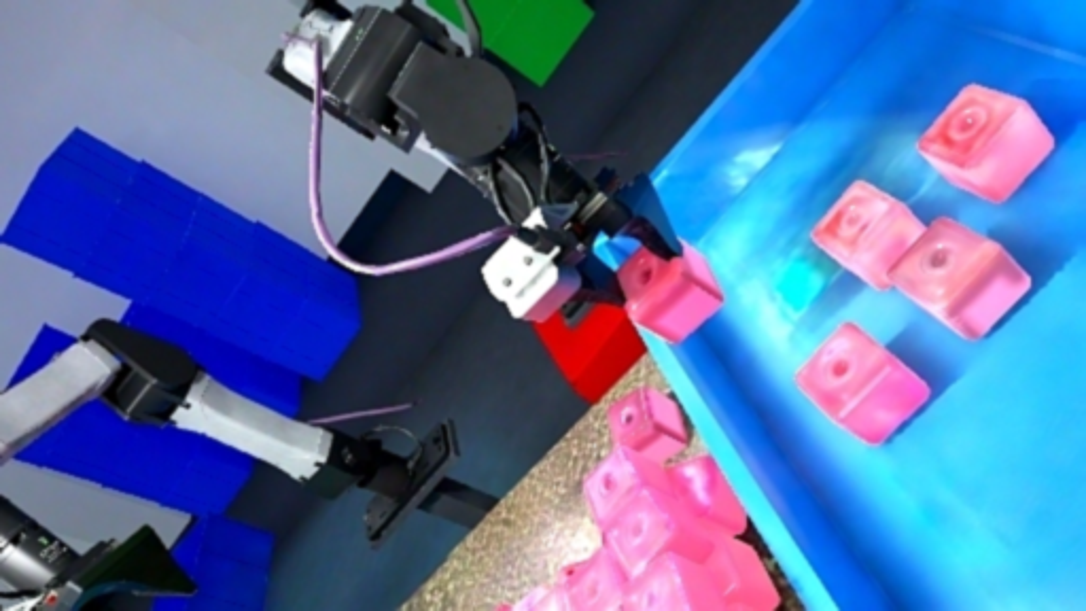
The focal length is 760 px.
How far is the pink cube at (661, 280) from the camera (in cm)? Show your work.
Actual span ~ 7.5 cm
Opposite edges: (634, 250), (699, 324)
Span in pixels = sqrt((699 - 634)**2 + (324 - 250)**2) = 98 px
Distance = focal length * actual span / span in pixels = 760 * 7.5 / 98 = 58.2 cm
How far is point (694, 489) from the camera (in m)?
0.63
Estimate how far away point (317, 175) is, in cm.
48.2
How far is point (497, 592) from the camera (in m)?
0.85
